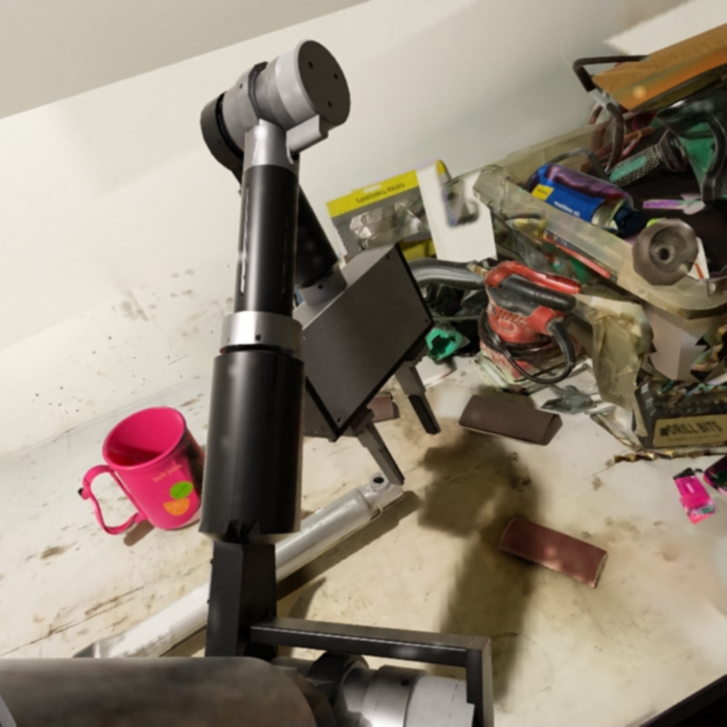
Is the pink mug at (x=157, y=446) nearer to the camera than the point at (x=259, y=645), or the other way round?

The point at (x=259, y=645).

How far is the blue container at (x=549, y=182) from me, looking through this camera, in centimetres?

73.4 cm.

Please tell me the depth of the red sander at (x=518, y=346) as seen from the camera. In centimetres, please.

66.2 cm.

Along the viewing direction, how far away is the brown sandpaper at (x=570, y=561), in centimetres?

50.2 cm.

